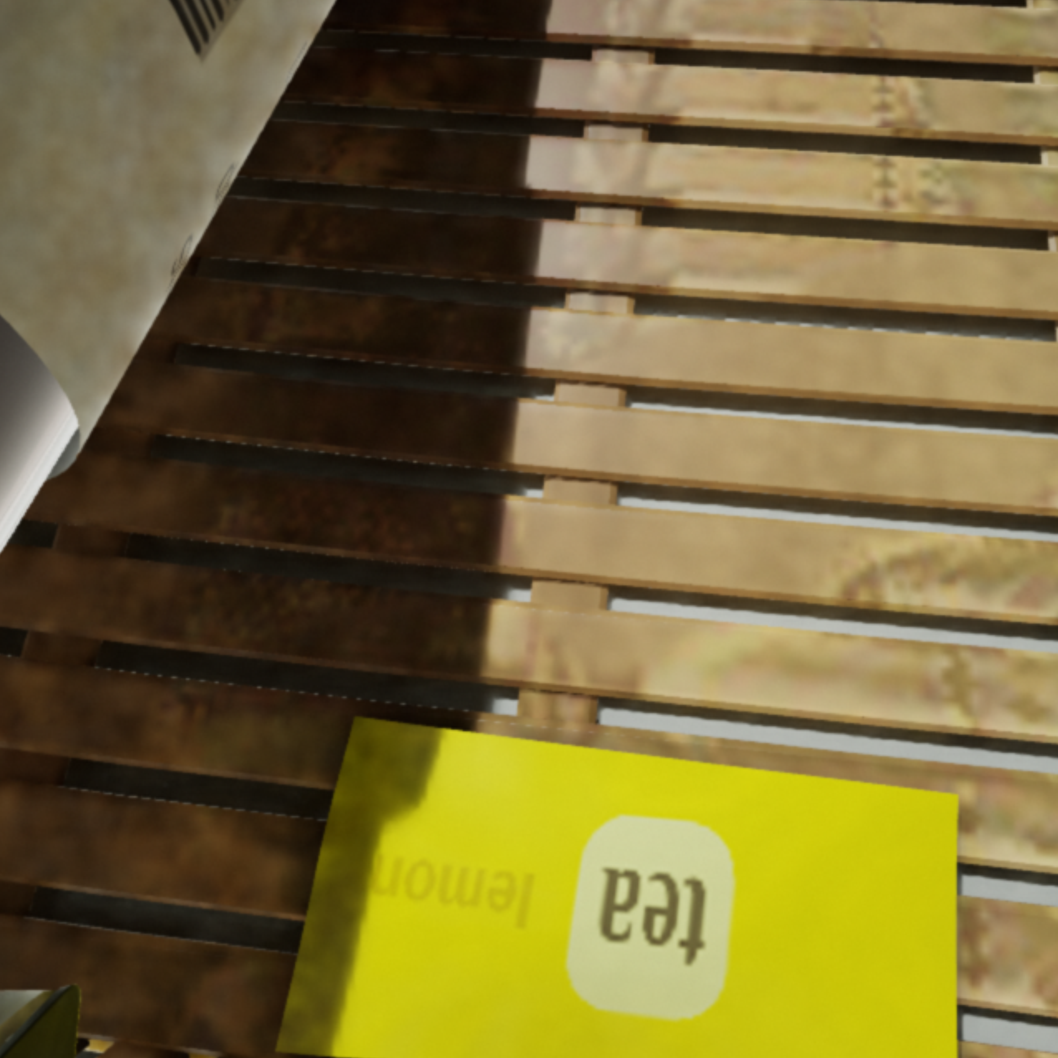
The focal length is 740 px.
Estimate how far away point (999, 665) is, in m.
0.083
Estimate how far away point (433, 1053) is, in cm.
6.8
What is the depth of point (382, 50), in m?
0.108
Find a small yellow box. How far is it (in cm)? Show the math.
Pixel: (854, 960)
Edges: (313, 883), (956, 945)
Apparent span = √((956 − 313)² + (945 − 883)²) = 646 px
Actual span ≈ 6.3 cm
Distance = focal length × actual span ÷ apparent span = 740 × 6.3 ÷ 646 = 7.2 cm
